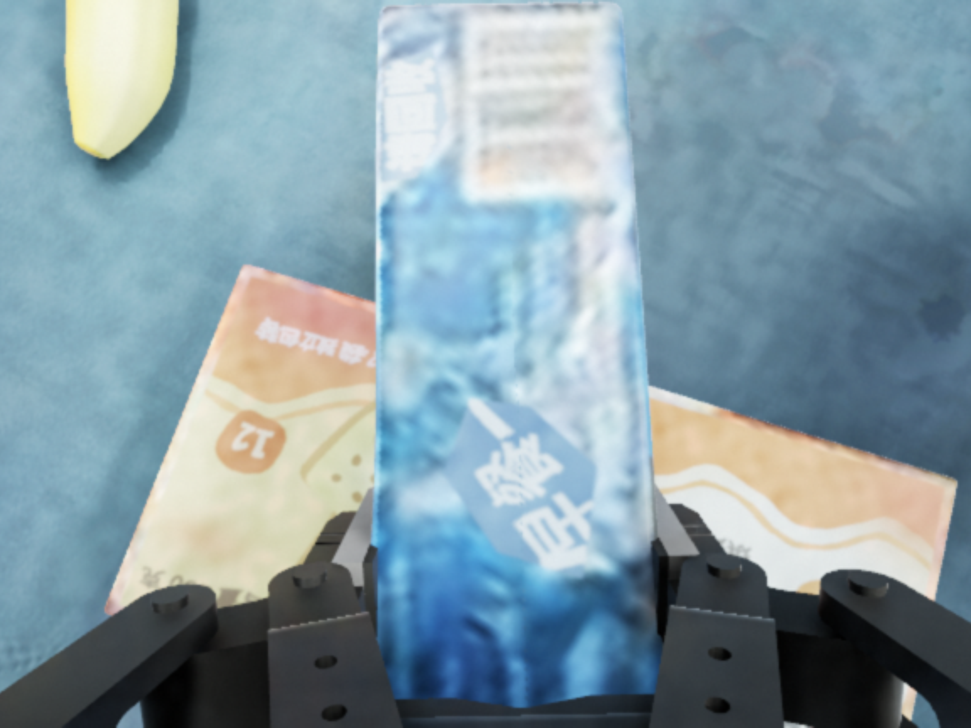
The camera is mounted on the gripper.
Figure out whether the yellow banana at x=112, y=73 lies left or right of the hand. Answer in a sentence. The answer is left.
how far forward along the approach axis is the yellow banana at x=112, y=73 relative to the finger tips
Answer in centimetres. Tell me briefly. 10.7cm along the approach axis.
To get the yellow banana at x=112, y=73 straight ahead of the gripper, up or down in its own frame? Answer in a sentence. It's up in the gripper's frame.
